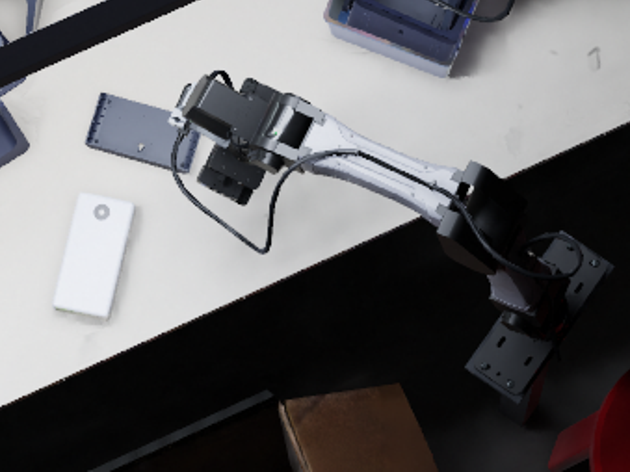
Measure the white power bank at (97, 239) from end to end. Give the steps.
Actual size: about 15.2 cm
Edges: (79, 315), (108, 197)
Size in the image = sqrt((108 - 79)^2 + (315 - 197)^2) = 122 px
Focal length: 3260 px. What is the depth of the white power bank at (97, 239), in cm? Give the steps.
Depth = focal length * actual size / size in the image = 3260 * 15.2 / 122 = 406.2 cm
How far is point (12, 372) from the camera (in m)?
4.020
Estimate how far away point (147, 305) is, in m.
4.036
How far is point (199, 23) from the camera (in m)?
4.123
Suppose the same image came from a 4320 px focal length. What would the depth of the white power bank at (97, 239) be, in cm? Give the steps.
Depth = focal length * actual size / size in the image = 4320 * 15.2 / 122 = 538.2 cm
